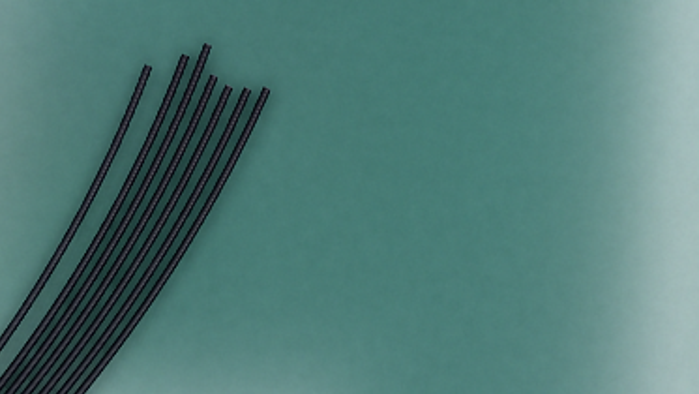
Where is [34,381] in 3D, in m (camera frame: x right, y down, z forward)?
(-0.159, 0.093, 0.804)

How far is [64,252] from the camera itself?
32.05 inches

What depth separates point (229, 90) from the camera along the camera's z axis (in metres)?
0.830

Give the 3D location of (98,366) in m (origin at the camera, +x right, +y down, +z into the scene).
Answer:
(-0.127, 0.086, 0.808)

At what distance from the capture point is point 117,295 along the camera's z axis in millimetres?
813

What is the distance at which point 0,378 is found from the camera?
803 millimetres

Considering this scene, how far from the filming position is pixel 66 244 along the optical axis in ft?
2.667

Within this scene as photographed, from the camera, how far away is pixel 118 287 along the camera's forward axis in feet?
2.667

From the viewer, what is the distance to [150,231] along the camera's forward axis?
2.689 feet

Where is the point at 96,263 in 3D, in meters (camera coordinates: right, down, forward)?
(-0.129, 0.034, 0.814)

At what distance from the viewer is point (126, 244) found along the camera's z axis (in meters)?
0.816

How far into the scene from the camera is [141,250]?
2.679 ft
